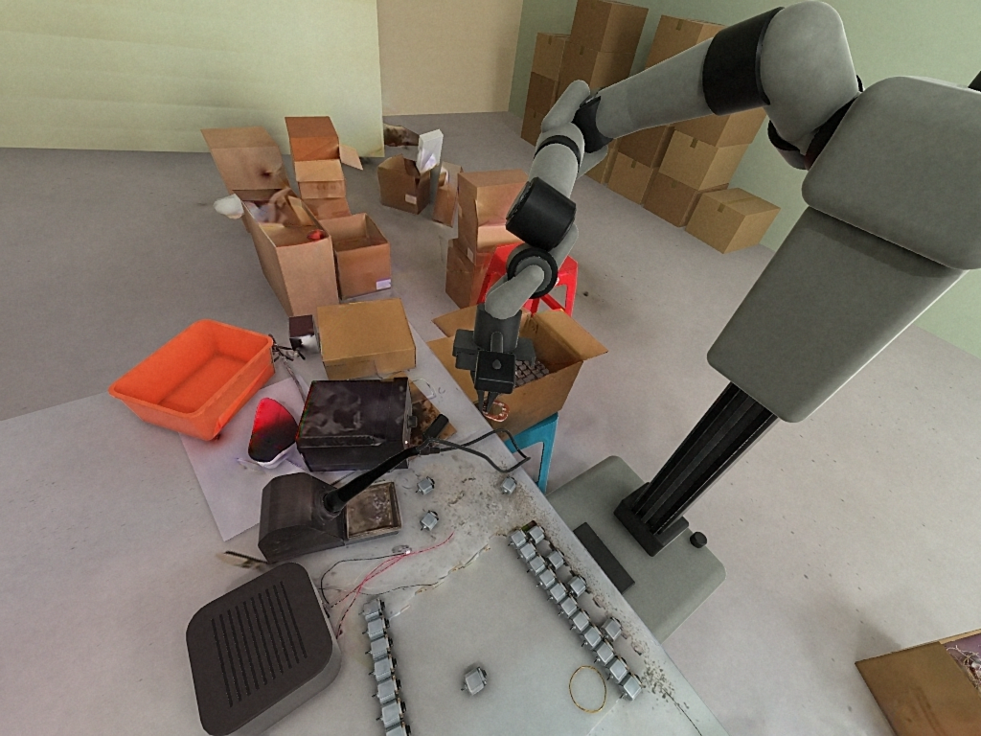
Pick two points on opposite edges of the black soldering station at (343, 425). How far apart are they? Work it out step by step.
Actual size ~ 16.0 cm
Opposite edges: (298, 427), (416, 422)
Size in the image = sqrt((416 - 298)**2 + (427 - 422)**2) = 118 px
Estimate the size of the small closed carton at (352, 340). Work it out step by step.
Actual size ~ 15.6 cm
Opposite edges: (320, 344), (411, 334)
Size in the image = sqrt((411 - 320)**2 + (344 - 334)**2) = 92 px
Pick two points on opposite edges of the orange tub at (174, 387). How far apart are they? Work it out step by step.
Actual size ~ 15.4 cm
Opposite edges: (167, 343), (236, 412)
Size in the image = sqrt((236 - 167)**2 + (412 - 343)**2) = 98 px
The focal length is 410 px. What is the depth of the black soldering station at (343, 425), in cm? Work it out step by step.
Distance from the camera = focal length * actual size / size in the image = 410 * 16.0 / 118 = 55.6 cm
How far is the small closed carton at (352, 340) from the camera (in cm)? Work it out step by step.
Distance from the camera = focal length * actual size / size in the image = 410 * 15.6 / 92 = 69.5 cm
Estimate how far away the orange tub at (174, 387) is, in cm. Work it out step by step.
Distance from the camera = focal length * actual size / size in the image = 410 * 15.4 / 98 = 64.4 cm
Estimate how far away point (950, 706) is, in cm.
99.0
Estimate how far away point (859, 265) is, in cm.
48.5
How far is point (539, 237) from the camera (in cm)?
44.2
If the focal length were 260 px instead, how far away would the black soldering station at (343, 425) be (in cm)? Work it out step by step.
Distance from the camera = focal length * actual size / size in the image = 260 * 16.0 / 118 = 35.3 cm
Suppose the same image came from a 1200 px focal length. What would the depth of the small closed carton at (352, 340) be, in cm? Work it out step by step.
Distance from the camera = focal length * actual size / size in the image = 1200 * 15.6 / 92 = 203.5 cm
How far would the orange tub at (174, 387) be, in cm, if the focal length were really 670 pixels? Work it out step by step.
Distance from the camera = focal length * actual size / size in the image = 670 * 15.4 / 98 = 105.3 cm
